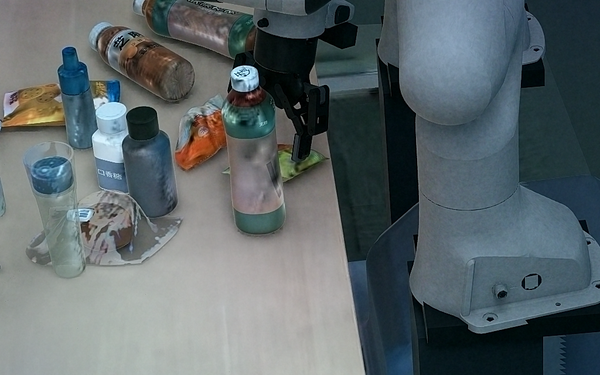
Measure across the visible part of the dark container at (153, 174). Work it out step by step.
True span ≈ 5.9 cm
Edges: (126, 178), (174, 171)
Apparent span = √((174 − 126)² + (178 − 171)²) = 49 px
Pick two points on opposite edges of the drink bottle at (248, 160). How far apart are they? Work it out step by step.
True span ≈ 5.9 cm
Edges: (229, 163), (278, 158)
Apparent span = √((278 − 229)² + (163 − 158)²) = 49 px
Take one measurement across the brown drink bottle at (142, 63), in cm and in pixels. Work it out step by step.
True span ≈ 5.9 cm
Edges: (133, 80), (156, 42)
Apparent span = √((156 − 133)² + (80 − 42)²) = 44 px
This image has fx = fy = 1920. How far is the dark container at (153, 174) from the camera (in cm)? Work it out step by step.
Depth = focal length × true span ÷ apparent span = 1920 × 5.9 ÷ 49 = 231.2 cm
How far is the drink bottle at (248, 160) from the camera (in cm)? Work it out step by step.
Depth = focal length × true span ÷ apparent span = 1920 × 5.9 ÷ 49 = 231.2 cm
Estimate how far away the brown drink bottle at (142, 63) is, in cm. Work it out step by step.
Depth = focal length × true span ÷ apparent span = 1920 × 5.9 ÷ 44 = 257.5 cm
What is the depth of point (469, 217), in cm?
206.1
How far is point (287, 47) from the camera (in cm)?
228.8
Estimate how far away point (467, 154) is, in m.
2.015
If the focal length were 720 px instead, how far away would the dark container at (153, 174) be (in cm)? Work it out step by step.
Depth = focal length × true span ÷ apparent span = 720 × 5.9 ÷ 49 = 86.7 cm
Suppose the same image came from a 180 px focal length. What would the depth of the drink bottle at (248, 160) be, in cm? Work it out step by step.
Depth = focal length × true span ÷ apparent span = 180 × 5.9 ÷ 49 = 21.7 cm
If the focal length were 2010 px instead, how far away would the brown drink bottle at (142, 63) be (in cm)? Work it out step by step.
Depth = focal length × true span ÷ apparent span = 2010 × 5.9 ÷ 44 = 269.5 cm
